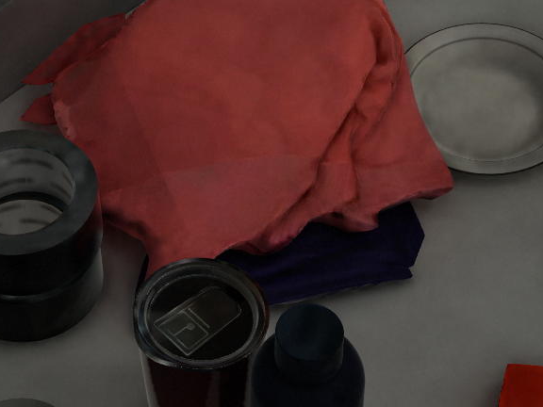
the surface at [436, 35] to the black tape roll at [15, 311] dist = 43 cm.
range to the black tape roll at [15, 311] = 156 cm.
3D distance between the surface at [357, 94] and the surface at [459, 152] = 10 cm.
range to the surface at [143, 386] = 157 cm.
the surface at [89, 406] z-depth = 156 cm.
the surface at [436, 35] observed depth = 175 cm.
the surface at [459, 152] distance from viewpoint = 170 cm.
